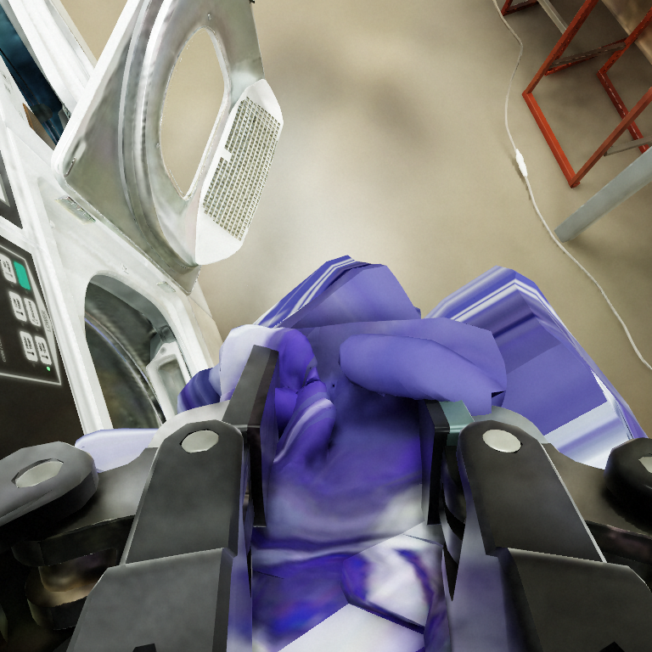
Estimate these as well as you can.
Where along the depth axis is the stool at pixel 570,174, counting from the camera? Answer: 144.3 cm
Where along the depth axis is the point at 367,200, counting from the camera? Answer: 143.0 cm
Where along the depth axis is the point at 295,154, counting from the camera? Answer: 147.1 cm
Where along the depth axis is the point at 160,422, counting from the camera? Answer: 95.2 cm
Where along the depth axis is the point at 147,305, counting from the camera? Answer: 77.1 cm
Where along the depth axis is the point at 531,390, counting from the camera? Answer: 11.4 cm
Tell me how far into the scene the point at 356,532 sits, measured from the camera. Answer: 7.6 cm
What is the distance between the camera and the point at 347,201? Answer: 142.8 cm
